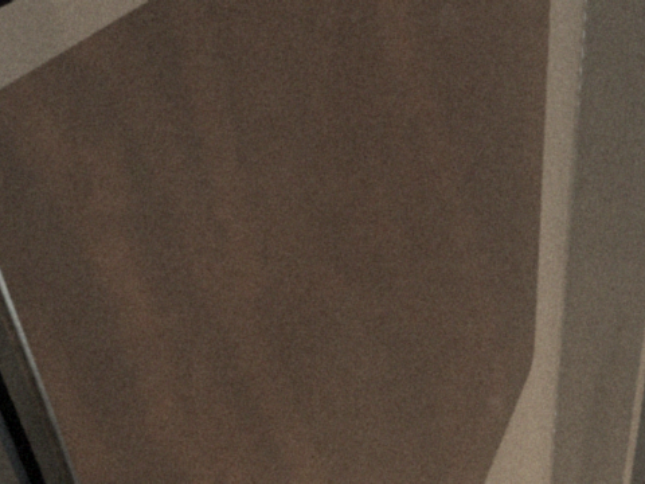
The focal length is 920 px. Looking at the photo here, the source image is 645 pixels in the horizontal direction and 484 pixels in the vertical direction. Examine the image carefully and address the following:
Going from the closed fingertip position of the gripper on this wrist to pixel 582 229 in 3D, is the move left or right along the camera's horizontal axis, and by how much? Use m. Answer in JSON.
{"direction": "right", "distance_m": 0.143}

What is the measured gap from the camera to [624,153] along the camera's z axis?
1.571 feet

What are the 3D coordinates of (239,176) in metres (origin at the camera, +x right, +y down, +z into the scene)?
(-0.011, -0.009, 0.128)

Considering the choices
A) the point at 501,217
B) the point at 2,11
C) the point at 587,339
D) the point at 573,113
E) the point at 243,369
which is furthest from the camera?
the point at 587,339

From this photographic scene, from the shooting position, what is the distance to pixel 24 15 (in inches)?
3.41

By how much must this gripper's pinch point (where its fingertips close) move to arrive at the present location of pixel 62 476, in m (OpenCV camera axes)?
(-0.034, 0.005, 0.010)

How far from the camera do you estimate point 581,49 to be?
1.498 ft

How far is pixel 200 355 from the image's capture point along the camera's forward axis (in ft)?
0.418

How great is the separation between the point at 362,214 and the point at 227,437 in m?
0.052

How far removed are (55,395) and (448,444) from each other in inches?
7.02

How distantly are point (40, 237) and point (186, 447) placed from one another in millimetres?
46

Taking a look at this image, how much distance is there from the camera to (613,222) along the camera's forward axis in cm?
50.4

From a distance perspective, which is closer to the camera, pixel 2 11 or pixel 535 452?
pixel 2 11

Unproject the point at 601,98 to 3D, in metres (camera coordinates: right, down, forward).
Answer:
(0.142, -0.073, 0.468)

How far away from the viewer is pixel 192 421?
0.423 ft

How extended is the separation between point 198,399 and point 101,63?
0.170 ft

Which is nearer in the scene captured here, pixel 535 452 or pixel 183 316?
pixel 183 316

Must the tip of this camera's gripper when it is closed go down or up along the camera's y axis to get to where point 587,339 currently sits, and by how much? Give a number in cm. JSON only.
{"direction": "down", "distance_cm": 3.7}

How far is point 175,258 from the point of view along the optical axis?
0.117 m

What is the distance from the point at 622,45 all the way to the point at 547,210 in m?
0.088

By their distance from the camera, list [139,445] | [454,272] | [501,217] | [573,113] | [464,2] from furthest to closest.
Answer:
[573,113] > [501,217] > [454,272] > [464,2] > [139,445]

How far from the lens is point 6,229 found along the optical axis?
3.54 inches

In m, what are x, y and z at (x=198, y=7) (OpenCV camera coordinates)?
(-0.015, -0.028, 0.112)

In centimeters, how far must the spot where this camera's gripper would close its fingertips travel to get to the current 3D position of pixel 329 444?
8.2

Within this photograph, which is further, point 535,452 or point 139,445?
point 535,452

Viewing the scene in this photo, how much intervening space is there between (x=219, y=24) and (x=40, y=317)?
0.144ft

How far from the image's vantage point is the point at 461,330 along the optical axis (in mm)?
253
